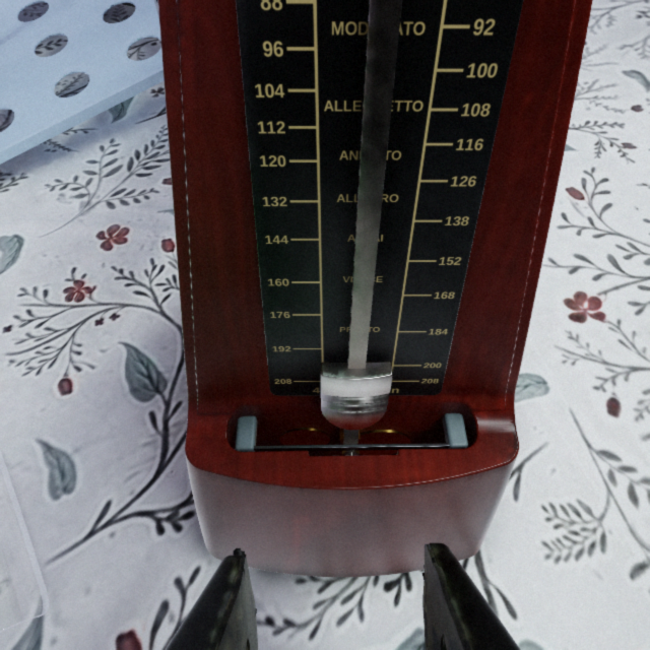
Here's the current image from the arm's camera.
Which one is more distant from the lens: the spot at 526,393 or the spot at 223,99? Answer: spot at 526,393
Does the spot at 604,324 fall at a range of less than 6 inches from the camera? True or false? Answer: false
Which of the spot at 608,26 and the spot at 453,462 is the camera farther from? Answer: spot at 608,26
How do the spot at 139,533 and the spot at 83,60 compare, which is closer to the camera? Answer: spot at 139,533
The spot at 139,533 from the spot at 526,393, distance, in inches? Answer: 6.0
